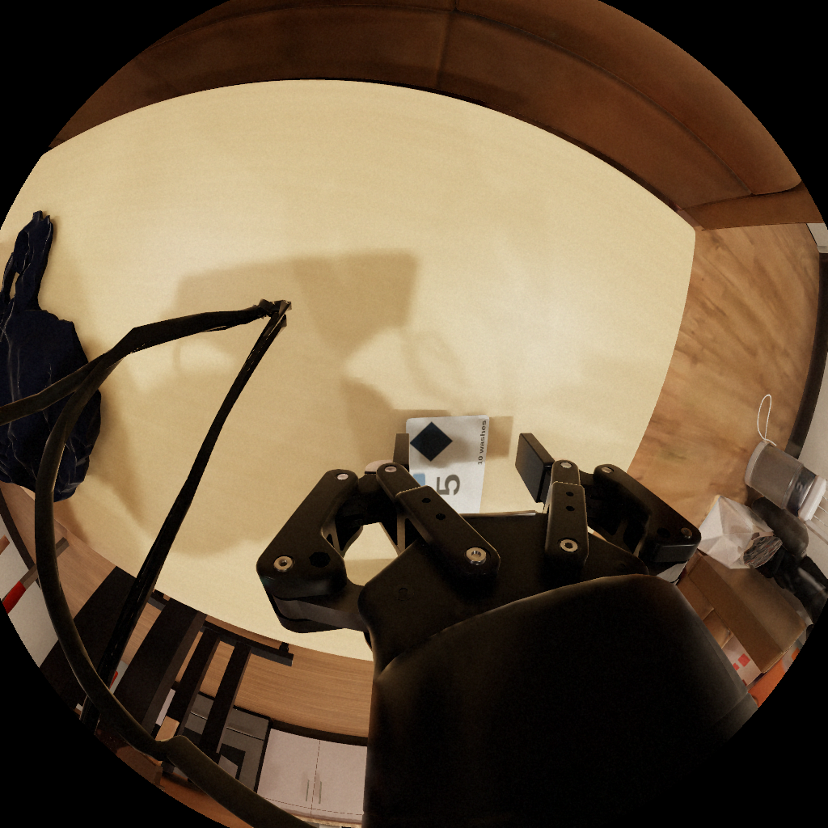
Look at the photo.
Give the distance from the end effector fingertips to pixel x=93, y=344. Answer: 0.298 metres.
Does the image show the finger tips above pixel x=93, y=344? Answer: No.
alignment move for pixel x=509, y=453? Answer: Right 0.033 metres / down 0.012 metres.
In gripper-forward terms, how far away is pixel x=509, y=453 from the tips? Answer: 0.015 metres.
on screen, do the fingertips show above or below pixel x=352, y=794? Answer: Above.
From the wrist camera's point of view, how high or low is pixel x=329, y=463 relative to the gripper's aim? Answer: Down 0.018 metres.
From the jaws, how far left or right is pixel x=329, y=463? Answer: Left 0.080 metres.
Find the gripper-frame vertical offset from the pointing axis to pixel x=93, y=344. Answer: Up 0.076 metres.
